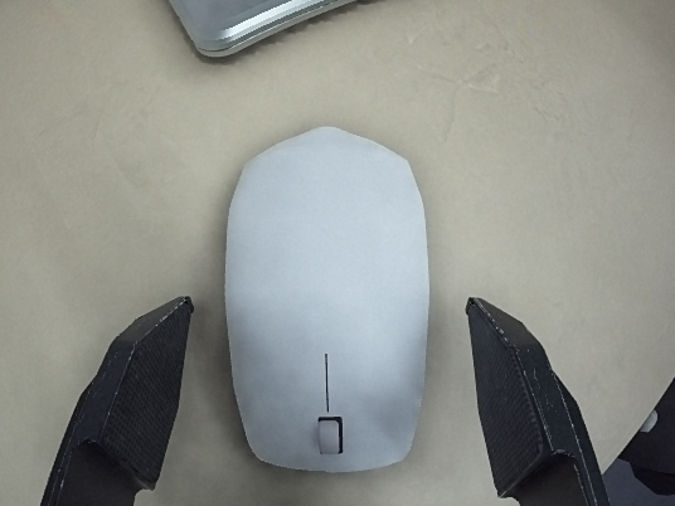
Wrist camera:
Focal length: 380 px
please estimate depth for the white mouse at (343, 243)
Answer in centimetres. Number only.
10.2
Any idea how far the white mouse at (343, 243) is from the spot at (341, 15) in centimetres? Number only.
11.2
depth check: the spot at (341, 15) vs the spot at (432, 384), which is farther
spot at (341, 15)
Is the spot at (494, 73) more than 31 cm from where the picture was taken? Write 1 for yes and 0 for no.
0
